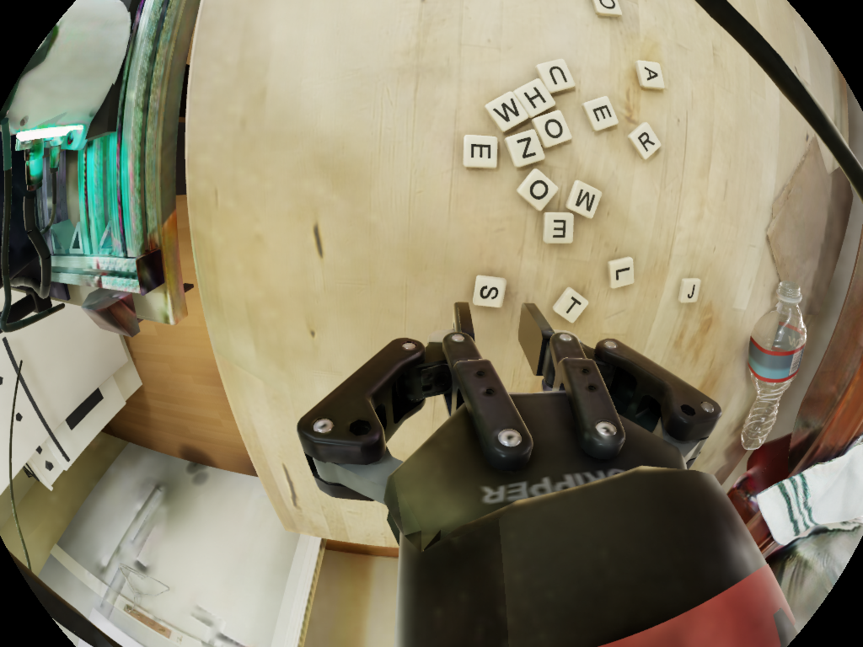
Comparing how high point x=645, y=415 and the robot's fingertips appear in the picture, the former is lower.
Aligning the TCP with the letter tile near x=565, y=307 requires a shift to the right.
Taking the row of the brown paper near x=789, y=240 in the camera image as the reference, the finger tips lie below it.
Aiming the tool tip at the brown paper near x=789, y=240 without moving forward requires 12.0 inches to the right and 2.7 inches up.
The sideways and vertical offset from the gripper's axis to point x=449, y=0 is 0.9 inches to the left and 7.4 inches up.
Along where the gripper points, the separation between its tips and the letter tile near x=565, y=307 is 1.4 inches.
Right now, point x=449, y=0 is 7.6 inches from the gripper tips.
